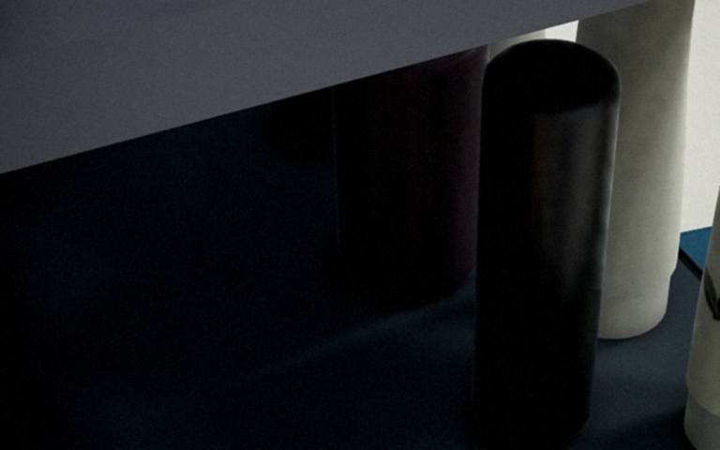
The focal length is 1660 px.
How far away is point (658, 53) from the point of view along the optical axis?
563 millimetres

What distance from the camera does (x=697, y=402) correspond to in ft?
1.919

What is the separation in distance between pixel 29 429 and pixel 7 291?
8.2 centimetres

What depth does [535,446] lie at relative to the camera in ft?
1.959

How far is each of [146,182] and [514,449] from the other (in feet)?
0.732

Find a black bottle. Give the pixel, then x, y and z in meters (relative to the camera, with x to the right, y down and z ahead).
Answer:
(536,238), at (0.057, 0.004, 0.538)

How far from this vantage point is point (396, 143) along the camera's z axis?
61.8 cm

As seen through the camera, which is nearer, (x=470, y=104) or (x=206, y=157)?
(x=470, y=104)

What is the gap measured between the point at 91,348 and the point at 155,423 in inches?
2.00

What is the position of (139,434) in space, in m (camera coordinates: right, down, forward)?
(-0.081, 0.077, 0.611)

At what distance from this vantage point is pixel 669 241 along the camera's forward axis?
0.622 meters

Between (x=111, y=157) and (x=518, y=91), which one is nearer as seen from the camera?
(x=518, y=91)

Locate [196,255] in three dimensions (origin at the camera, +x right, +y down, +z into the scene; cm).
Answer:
(-6.8, 1.3, 69.2)

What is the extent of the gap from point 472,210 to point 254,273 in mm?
96

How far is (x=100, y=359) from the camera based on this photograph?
0.643 metres

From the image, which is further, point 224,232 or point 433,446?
point 224,232

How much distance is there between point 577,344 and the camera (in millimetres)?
571

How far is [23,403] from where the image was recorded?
625 millimetres
